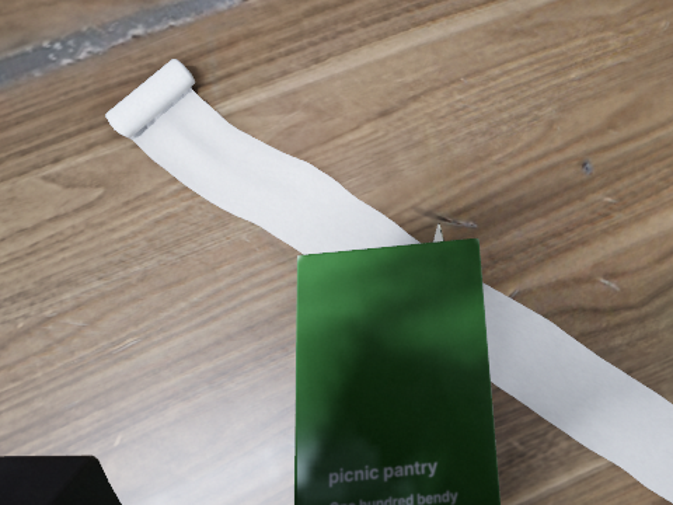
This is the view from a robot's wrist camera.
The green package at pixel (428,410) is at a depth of 12.6 cm.
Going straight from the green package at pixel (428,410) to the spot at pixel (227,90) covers 24.9 cm.
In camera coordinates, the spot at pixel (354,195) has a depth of 28.6 cm.
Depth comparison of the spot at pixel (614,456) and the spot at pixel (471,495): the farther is the spot at pixel (614,456).
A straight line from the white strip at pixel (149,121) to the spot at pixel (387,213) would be 15.7 cm long.
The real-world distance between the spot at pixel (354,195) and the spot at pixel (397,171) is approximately 3.1 cm.
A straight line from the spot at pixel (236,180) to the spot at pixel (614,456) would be 27.1 cm long.
